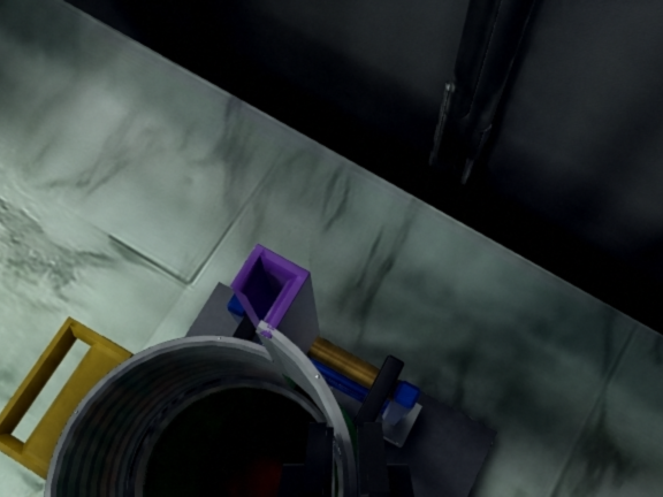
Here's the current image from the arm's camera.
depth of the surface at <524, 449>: 486 millimetres
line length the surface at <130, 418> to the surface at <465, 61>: 390 millimetres
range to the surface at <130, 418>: 308 millimetres
